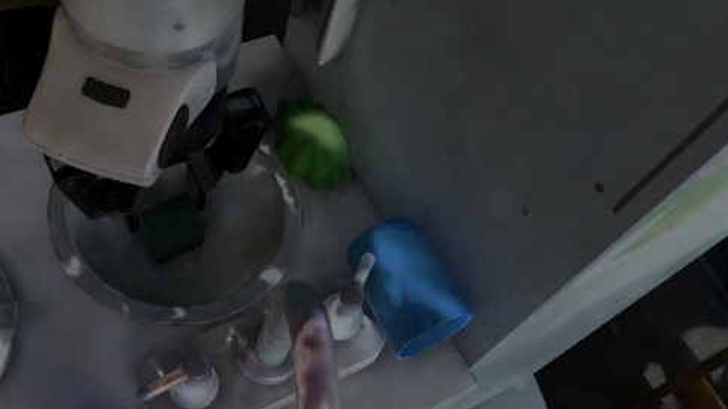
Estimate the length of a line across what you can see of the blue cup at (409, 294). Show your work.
Actual size ≈ 9.1 cm
Edges: (369, 227), (438, 343)
Size in the image = √((438 − 369)² + (343 − 227)²) = 135 px
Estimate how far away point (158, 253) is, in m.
0.576
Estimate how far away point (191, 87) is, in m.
0.390
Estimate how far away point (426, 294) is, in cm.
49.6
